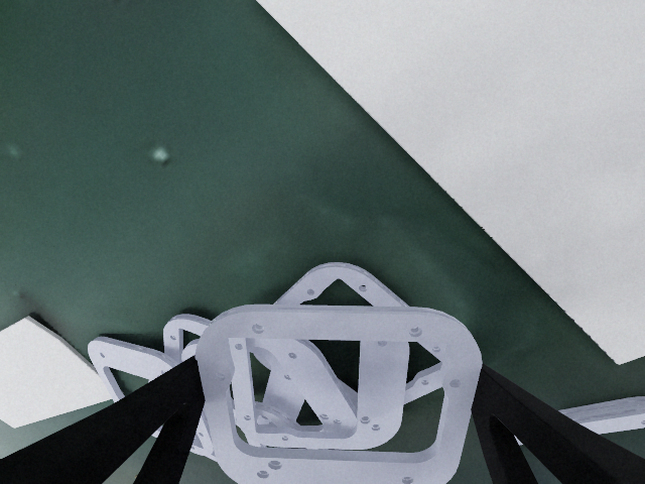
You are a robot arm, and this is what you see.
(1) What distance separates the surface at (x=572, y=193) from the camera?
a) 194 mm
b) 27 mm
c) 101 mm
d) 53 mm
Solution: c) 101 mm
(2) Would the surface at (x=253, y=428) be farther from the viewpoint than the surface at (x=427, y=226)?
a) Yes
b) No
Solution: a) Yes
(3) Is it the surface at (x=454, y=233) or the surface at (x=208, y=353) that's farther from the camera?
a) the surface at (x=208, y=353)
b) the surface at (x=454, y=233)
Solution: b) the surface at (x=454, y=233)
